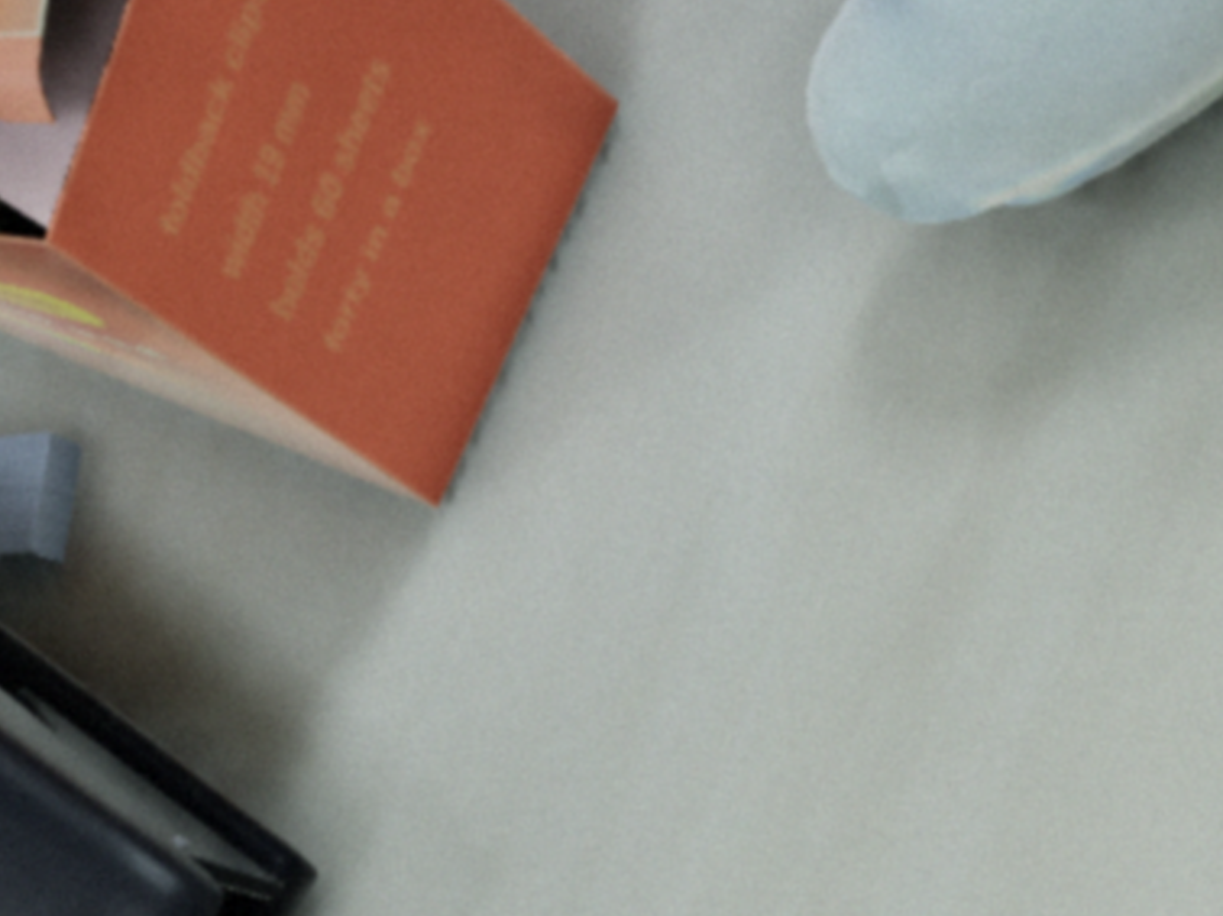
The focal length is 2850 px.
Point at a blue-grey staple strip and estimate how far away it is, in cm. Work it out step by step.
Pixel: (14, 480)
Edges: (14, 552), (34, 434)
Apparent span = √((34 - 14)² + (552 - 434)²) = 120 px
Real span ≈ 1.6 cm
Distance from the camera = focal length · real span / apparent span = 2850 · 1.6 / 120 = 38.0 cm
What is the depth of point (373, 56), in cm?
30.1
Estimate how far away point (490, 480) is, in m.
0.330
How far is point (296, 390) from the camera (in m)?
0.308
